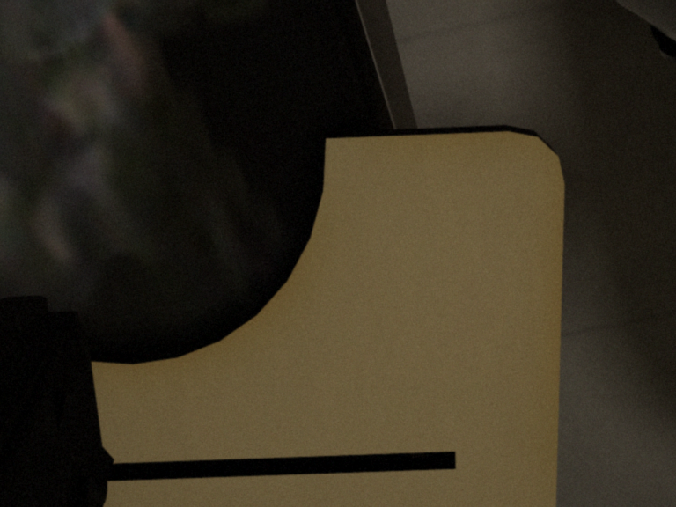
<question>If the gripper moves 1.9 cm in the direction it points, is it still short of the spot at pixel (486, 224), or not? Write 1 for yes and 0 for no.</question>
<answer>1</answer>
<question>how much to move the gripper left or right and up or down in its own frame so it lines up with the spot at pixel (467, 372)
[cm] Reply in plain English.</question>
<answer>To center the spot at pixel (467, 372) on the tool axis, the gripper moves 0.8 cm to the right and 2.0 cm down.</answer>
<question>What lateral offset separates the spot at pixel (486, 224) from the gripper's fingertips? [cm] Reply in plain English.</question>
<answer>The side offset from the fingertips to the spot at pixel (486, 224) works out to 0.9 cm to the right.</answer>
